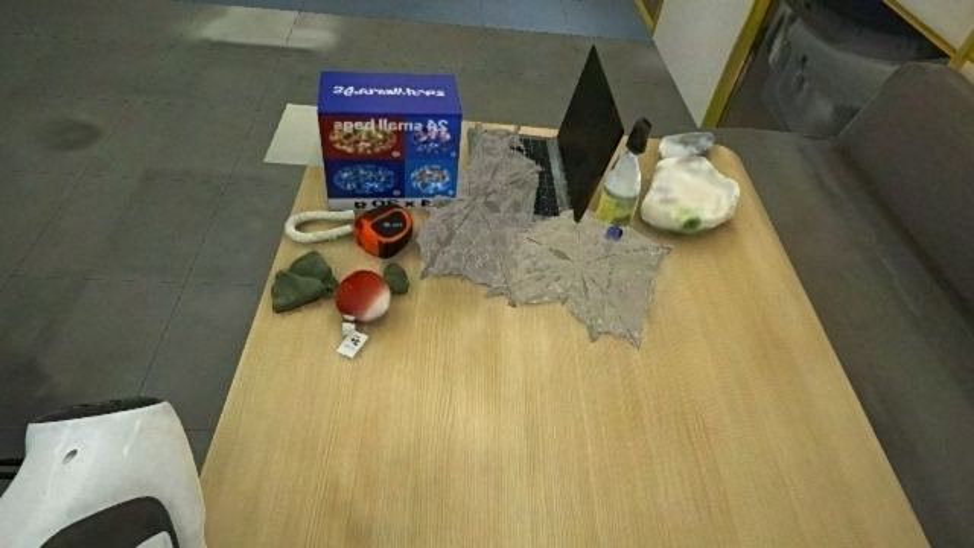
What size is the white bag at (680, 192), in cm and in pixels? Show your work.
True size ≈ 17.1 cm
Edge pixels: (651, 183), (734, 211)
Size in the image = √((734 - 651)² + (211 - 183)²) = 88 px
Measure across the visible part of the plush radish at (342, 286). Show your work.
True size ≈ 20.2 cm
Edge pixels: (274, 279), (404, 293)
Size in the image = √((404 - 274)² + (293 - 279)²) = 131 px
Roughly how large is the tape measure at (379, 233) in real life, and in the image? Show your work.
True size ≈ 10.0 cm
Edge pixels: (357, 245), (410, 218)
Size in the image = √((410 - 357)² + (245 - 218)²) = 59 px
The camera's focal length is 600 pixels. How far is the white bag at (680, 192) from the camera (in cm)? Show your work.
Depth = focal length · true size / size in the image = 600 · 17.1 / 88 = 116.6 cm
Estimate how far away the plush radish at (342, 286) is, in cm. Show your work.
Depth = focal length · true size / size in the image = 600 · 20.2 / 131 = 92.5 cm
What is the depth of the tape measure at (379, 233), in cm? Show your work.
Depth = focal length · true size / size in the image = 600 · 10.0 / 59 = 101.7 cm
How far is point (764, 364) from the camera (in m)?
0.926
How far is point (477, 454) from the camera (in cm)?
77.3
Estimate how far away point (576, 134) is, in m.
1.158
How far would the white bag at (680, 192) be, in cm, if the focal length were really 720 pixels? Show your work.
Depth = focal length · true size / size in the image = 720 · 17.1 / 88 = 139.9 cm
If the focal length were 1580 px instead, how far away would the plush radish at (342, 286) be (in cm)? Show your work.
Depth = focal length · true size / size in the image = 1580 · 20.2 / 131 = 243.6 cm
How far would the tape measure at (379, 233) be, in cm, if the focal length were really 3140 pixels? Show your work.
Depth = focal length · true size / size in the image = 3140 · 10.0 / 59 = 532.2 cm
